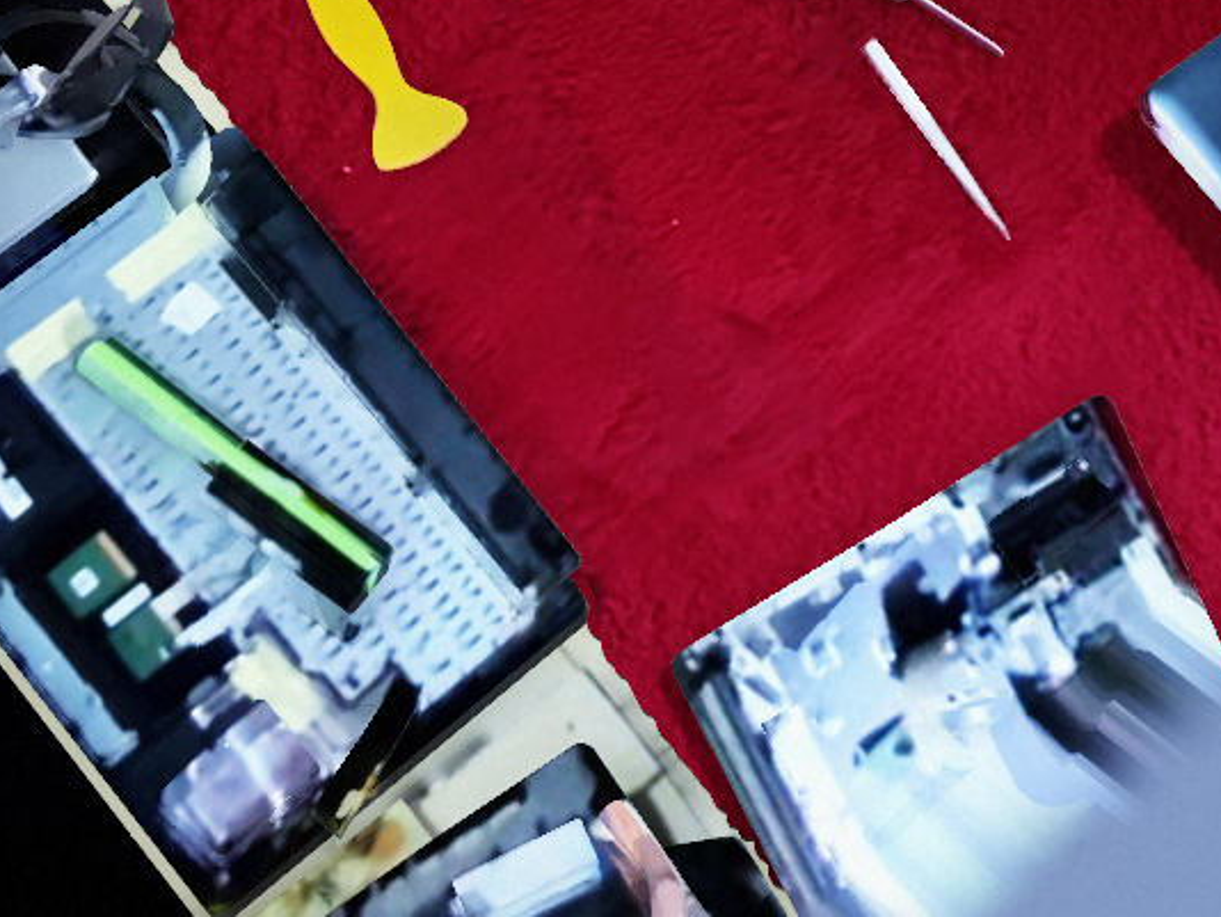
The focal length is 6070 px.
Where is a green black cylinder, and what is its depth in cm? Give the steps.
Position in the image: (238, 490)
Edge pixels: (203, 505), (251, 441)
Span in the image = √((251 − 203)² + (505 − 441)²) = 80 px
Physical span ≈ 4.0 cm
Depth = focal length × physical span ÷ span in the image = 6070 × 4.0 ÷ 80 = 303.5 cm
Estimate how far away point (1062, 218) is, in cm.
305.0
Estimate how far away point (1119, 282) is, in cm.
303.4
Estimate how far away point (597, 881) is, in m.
2.88
